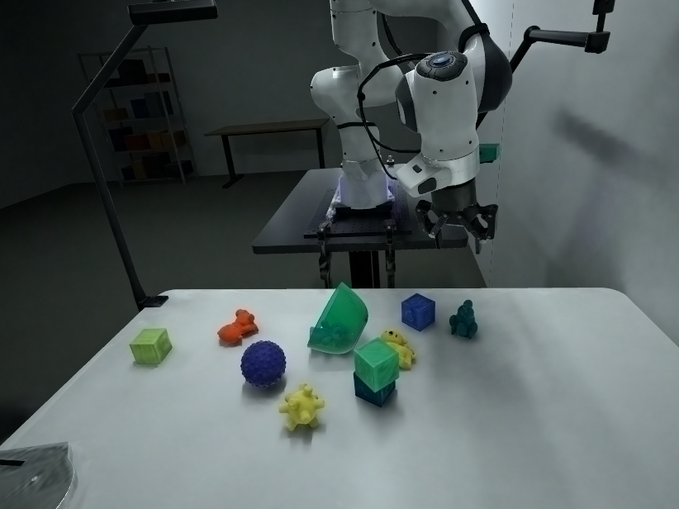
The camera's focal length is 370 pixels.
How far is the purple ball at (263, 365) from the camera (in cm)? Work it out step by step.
Physical size ≈ 8.2 cm
Edge pixels: (263, 341), (263, 387)
Apparent size = 387 - 341 = 46 px
Depth = focal length × physical size / apparent size = 370 × 8.2 / 46 = 66.0 cm
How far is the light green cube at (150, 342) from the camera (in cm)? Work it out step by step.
Physical size ≈ 7.5 cm
Edge pixels: (150, 328), (150, 364)
Apparent size = 364 - 328 = 36 px
Depth = focal length × physical size / apparent size = 370 × 7.5 / 36 = 77.1 cm
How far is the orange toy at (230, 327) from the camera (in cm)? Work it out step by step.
Physical size ≈ 8.5 cm
Edge pixels: (218, 334), (254, 317)
Apparent size = √((254 - 218)² + (334 - 317)²) = 40 px
Depth = focal length × physical size / apparent size = 370 × 8.5 / 40 = 78.6 cm
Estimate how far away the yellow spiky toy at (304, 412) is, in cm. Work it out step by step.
Physical size ≈ 7.1 cm
Edge pixels: (286, 394), (317, 425)
Apparent size = √((317 - 286)² + (425 - 394)²) = 44 px
Depth = focal length × physical size / apparent size = 370 × 7.1 / 44 = 59.7 cm
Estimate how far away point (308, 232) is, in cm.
108.1
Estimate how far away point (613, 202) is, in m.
0.93
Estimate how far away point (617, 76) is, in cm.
89.9
